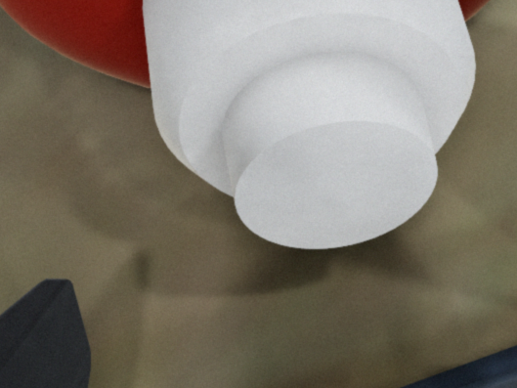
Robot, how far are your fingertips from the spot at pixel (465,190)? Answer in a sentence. The separation between the fingertips and the spot at pixel (465,190) measures 2.0 inches.
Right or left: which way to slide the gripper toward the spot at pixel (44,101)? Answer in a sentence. The side of the gripper that the spot at pixel (44,101) is on is the left.
